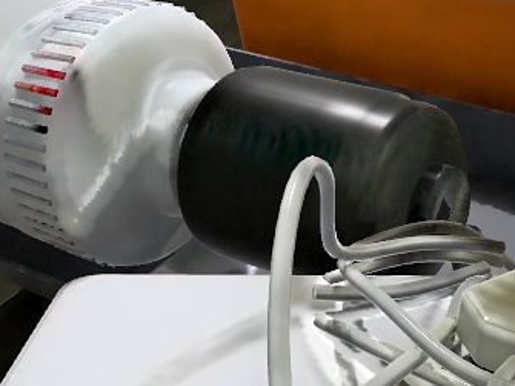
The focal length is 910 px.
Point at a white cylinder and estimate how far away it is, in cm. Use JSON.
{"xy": [62, 99], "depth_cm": 17.7}
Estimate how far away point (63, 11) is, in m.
0.195
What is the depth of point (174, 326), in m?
0.119
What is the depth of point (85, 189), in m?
0.181
